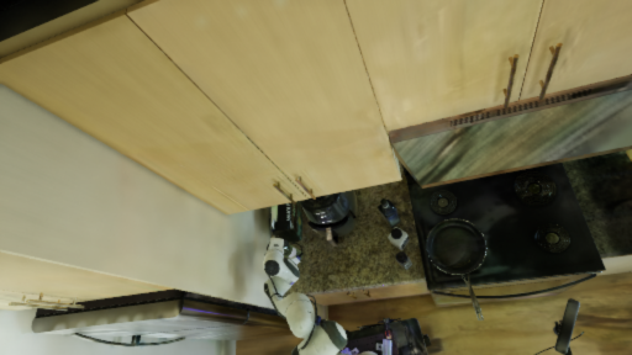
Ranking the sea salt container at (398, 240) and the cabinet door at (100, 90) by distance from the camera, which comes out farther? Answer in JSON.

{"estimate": "sea salt container"}

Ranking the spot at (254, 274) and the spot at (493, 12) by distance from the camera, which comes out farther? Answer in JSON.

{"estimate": "spot at (254, 274)"}

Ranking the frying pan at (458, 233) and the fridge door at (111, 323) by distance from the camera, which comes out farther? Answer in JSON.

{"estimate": "frying pan"}

